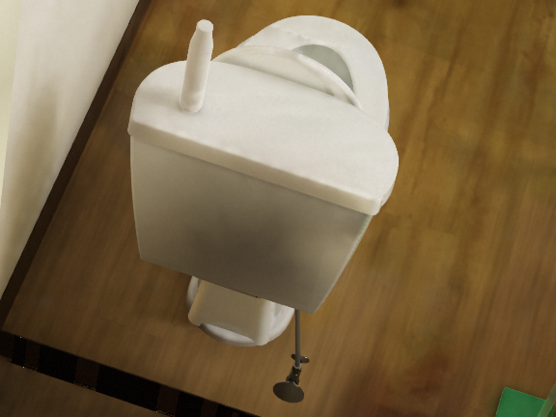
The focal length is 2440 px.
| farthest of the toilet tank lid seen at 319,134 and point 491,394 | Point 491,394. |
| point 173,403 vs the slim white bottle seen at 201,54 nearer | The slim white bottle seen at 201,54. |
| point 136,4 depth value | 5.33m. |
| spatial distance the slim white bottle seen at 201,54 to point 136,4 | 1.21m. |
| point 19,194 depth estimate | 4.63m. |
| point 5,337 distance from lens | 4.78m. |
| range to point 396,252 | 5.16m. |
| dist point 173,403 to the toilet tank lid seen at 319,134 | 0.78m. |
